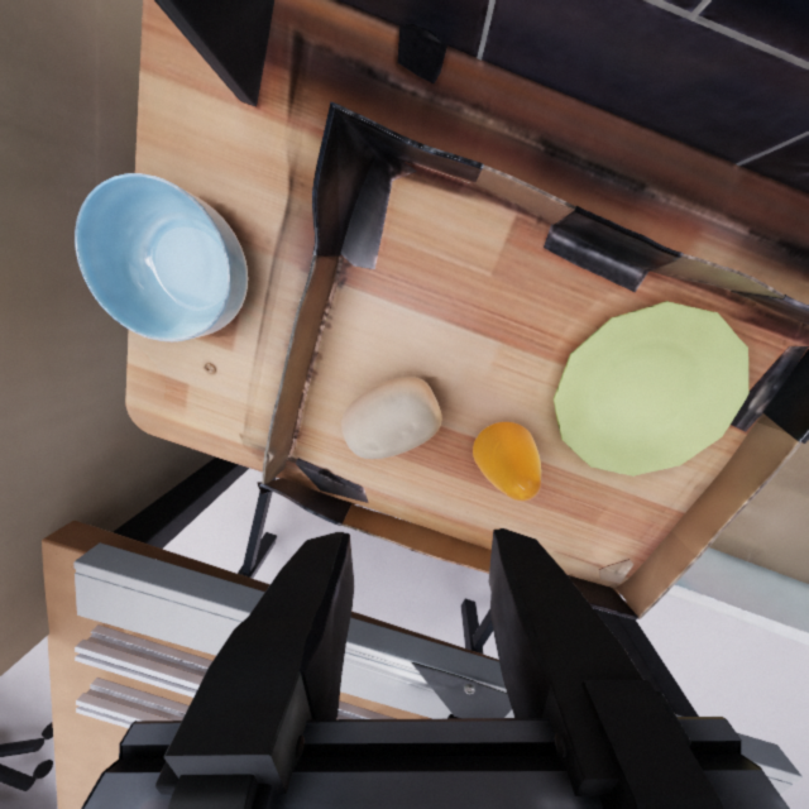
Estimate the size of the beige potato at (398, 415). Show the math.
True span: about 5.1 cm
Opposite edges: (346, 441), (435, 397)
Apparent span = sqrt((435 - 346)^2 + (441 - 397)^2) = 99 px
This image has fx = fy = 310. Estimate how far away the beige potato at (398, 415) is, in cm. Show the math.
Distance from the camera = focal length * true span / apparent span = 310 * 5.1 / 99 = 16.0 cm
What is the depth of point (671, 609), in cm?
88.4
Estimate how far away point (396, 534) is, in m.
0.20
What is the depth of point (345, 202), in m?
0.15
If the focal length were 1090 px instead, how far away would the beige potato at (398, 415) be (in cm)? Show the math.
Distance from the camera = focal length * true span / apparent span = 1090 * 5.1 / 99 = 56.2 cm
